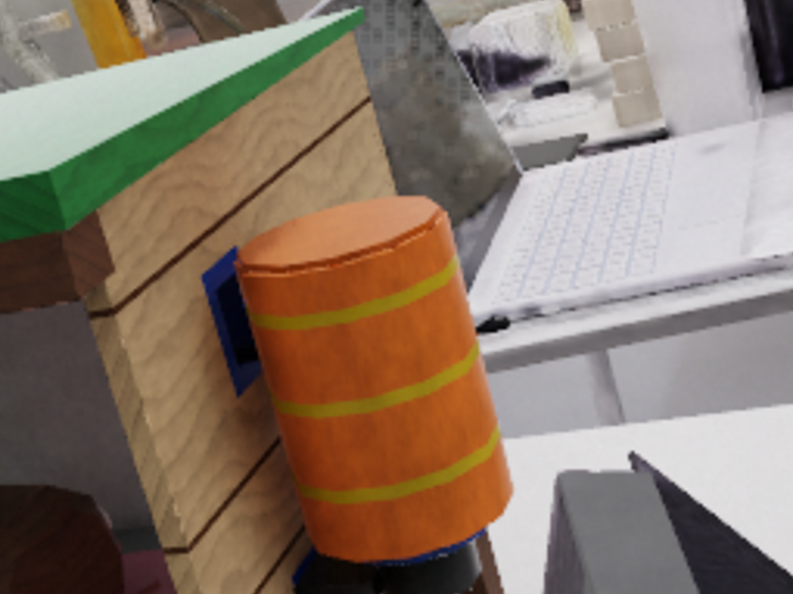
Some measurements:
Before I go further, how long is the orange cylinder? A rough figure will do. Tell me briefly.
I'd guess 8 cm.

I'm about to grab the orange cylinder. How wide is it? A rough figure will do. Tell me briefly.
About 5 cm across.

Report the depth value at the orange cylinder. A rough figure will do. Tell me briefly.
Depth: 38 cm.

